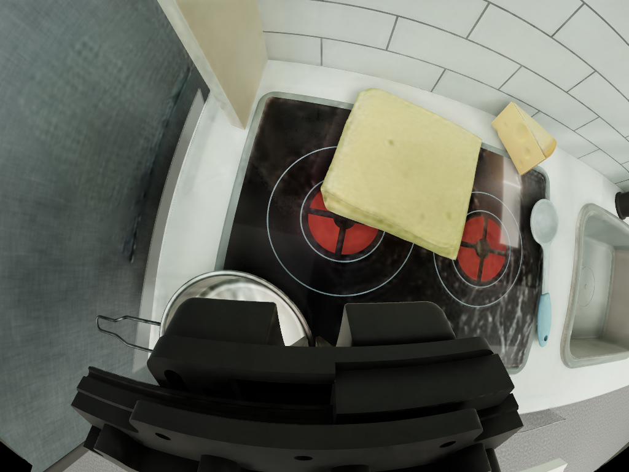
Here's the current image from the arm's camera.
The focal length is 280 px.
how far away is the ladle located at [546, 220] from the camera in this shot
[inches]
Roughly 7.3 inches
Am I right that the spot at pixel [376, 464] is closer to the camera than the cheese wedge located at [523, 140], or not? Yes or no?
Yes
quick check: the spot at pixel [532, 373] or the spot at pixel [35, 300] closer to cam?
The spot at pixel [35, 300]
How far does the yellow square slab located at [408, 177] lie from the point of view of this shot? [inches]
Roughly 7.3 inches
